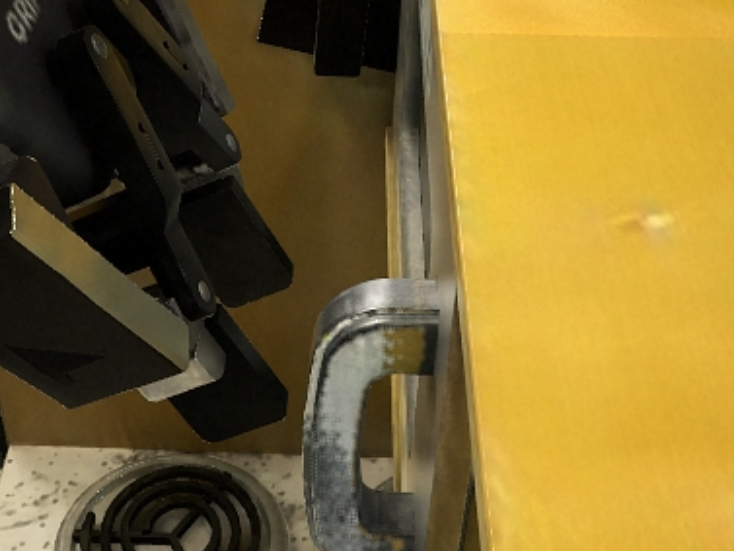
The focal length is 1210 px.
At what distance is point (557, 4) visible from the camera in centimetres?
33.4

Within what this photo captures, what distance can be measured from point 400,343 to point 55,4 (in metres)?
0.12

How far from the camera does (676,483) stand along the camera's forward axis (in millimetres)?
202

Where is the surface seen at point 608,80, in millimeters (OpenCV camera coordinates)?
(60, -49, 303)

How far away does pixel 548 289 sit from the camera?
9.43 inches

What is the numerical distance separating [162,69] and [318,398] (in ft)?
0.31

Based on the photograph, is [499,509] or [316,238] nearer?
[499,509]

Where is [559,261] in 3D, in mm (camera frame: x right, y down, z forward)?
(39, -3, 246)

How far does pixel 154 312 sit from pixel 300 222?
0.41m

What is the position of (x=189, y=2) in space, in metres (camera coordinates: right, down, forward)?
(-0.083, -0.127, 0.564)

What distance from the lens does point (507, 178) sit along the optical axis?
268mm

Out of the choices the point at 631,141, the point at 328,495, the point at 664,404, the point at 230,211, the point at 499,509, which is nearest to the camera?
the point at 499,509

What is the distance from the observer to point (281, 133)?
611mm

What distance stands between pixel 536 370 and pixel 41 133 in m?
0.10

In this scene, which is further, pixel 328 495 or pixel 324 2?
pixel 324 2

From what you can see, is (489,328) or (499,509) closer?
(499,509)

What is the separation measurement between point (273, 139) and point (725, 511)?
0.44 m

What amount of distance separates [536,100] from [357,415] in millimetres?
94

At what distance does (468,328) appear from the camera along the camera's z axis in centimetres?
23.0

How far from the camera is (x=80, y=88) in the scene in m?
0.24

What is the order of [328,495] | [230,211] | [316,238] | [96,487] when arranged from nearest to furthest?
[230,211] < [328,495] < [316,238] < [96,487]

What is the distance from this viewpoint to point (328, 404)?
317 millimetres

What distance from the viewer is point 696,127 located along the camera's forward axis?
0.946 ft
